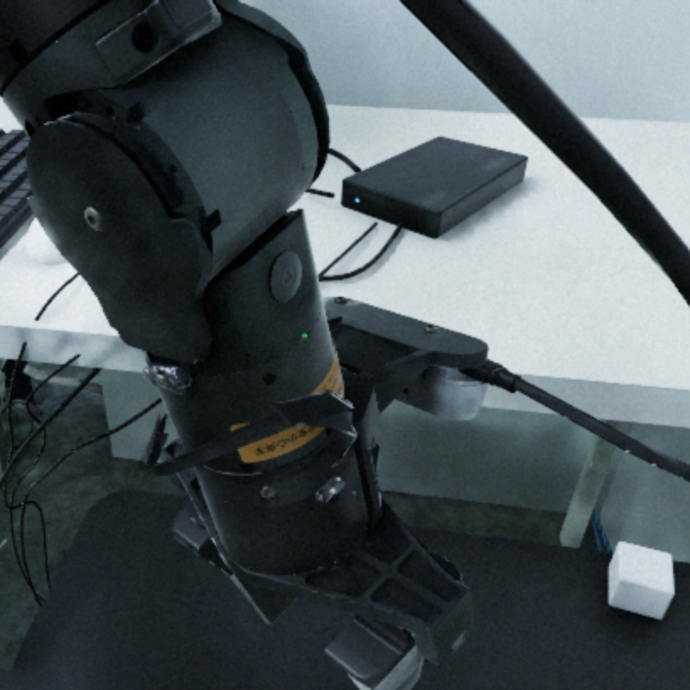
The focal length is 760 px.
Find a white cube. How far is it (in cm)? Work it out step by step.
Location: (648, 596)
Edge pixels: (633, 612), (649, 548)
Apparent size = sqrt((649 - 633)^2 + (612 - 548)^2) = 66 px
Real size ≈ 4.1 cm
Distance = focal length * real size / apparent size = 760 * 4.1 / 66 = 47.2 cm
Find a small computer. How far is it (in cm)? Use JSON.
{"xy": [461, 184], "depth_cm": 73.5}
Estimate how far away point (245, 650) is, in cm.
46.3
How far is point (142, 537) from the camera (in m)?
0.535
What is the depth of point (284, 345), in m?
0.209
